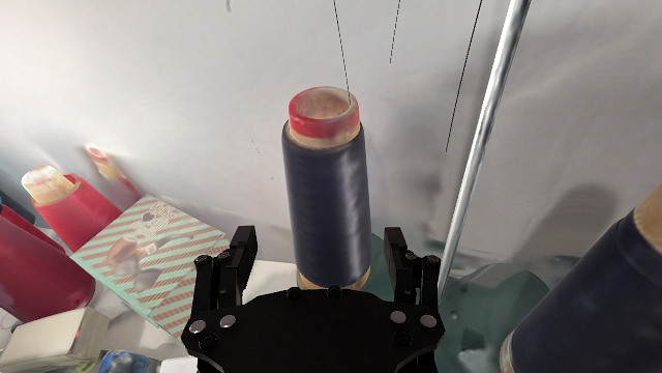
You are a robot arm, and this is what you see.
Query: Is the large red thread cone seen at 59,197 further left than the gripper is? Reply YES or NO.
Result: YES
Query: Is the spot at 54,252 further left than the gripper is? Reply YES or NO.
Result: YES
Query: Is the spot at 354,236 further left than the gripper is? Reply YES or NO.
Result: NO
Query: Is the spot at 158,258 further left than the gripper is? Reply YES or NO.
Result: YES
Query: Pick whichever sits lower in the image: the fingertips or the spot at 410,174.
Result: the fingertips
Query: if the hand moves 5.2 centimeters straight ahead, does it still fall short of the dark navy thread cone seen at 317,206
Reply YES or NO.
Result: NO
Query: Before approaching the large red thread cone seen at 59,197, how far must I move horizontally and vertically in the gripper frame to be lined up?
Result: 26.9 centimeters to the left, 5.4 centimeters down
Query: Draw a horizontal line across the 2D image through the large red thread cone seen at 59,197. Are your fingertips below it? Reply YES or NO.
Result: YES
